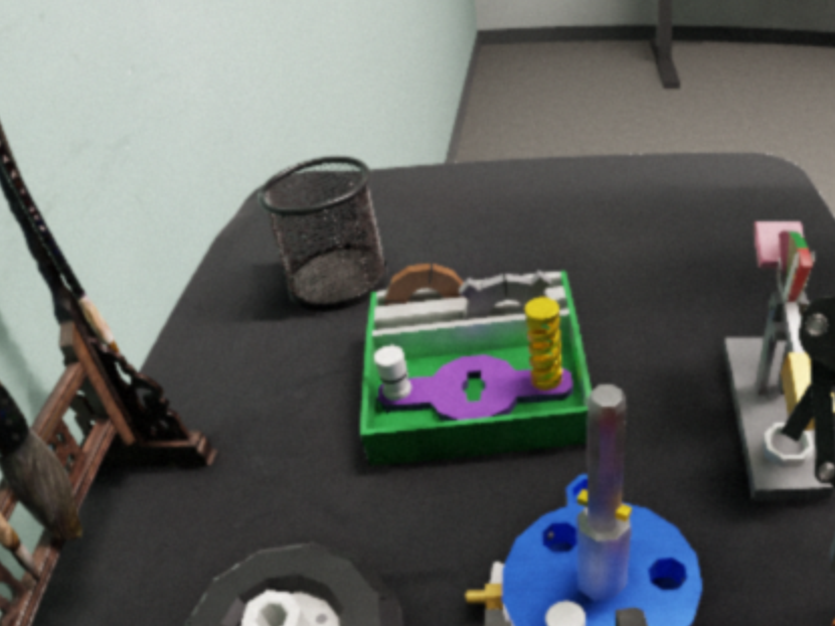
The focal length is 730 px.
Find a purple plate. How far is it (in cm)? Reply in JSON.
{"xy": [487, 369], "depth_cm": 46.8}
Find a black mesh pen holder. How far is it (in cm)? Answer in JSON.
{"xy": [343, 292], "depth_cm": 57.5}
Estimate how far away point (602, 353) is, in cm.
50.7
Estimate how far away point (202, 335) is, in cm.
55.9
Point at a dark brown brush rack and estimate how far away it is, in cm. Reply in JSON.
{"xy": [125, 427], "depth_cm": 41.9}
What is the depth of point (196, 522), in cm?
41.3
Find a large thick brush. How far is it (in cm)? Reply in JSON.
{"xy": [51, 480], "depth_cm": 30.9}
